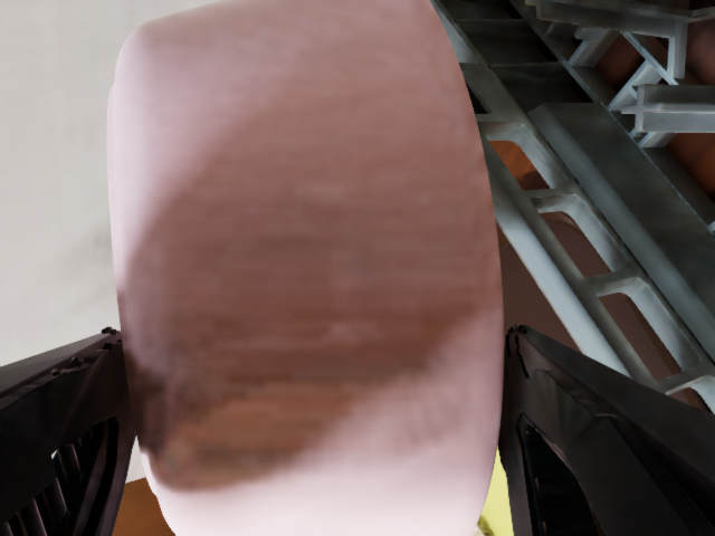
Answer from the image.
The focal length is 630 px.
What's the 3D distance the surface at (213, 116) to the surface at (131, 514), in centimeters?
About 110.4 centimeters.
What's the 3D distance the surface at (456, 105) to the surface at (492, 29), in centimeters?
About 24.1 centimeters.
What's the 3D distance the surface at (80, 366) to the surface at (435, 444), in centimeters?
About 4.6 centimeters.
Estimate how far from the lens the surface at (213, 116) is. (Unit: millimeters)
About 83 millimeters.
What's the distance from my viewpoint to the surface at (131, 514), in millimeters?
About 1037 millimeters.
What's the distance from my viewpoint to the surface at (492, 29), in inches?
About 11.8 inches.
